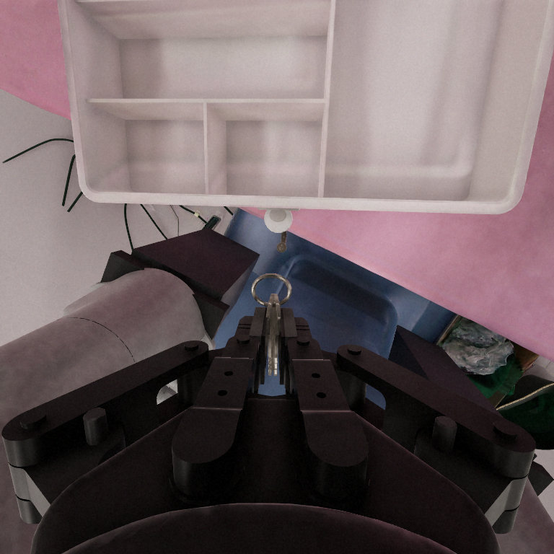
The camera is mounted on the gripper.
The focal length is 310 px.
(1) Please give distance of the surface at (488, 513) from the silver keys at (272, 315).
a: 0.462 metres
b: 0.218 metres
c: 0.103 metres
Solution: c
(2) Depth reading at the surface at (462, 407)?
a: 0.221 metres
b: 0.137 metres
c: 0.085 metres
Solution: c
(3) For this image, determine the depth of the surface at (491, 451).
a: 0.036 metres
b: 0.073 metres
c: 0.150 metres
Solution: b
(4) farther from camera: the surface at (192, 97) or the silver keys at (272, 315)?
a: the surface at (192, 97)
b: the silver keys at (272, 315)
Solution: a
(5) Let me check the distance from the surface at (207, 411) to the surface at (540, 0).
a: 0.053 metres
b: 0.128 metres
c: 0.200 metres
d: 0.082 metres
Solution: c
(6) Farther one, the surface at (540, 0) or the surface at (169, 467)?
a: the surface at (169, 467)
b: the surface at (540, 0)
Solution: b
